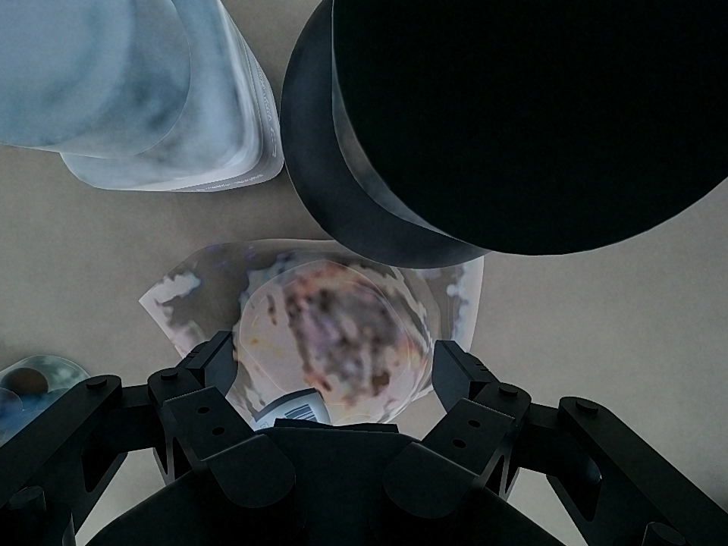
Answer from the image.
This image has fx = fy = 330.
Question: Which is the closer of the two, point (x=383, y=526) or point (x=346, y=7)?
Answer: point (x=346, y=7)

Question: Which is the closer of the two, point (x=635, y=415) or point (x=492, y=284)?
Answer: point (x=492, y=284)

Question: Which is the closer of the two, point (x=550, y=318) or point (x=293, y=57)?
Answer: point (x=293, y=57)

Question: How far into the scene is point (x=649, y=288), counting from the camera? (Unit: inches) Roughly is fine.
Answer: about 7in

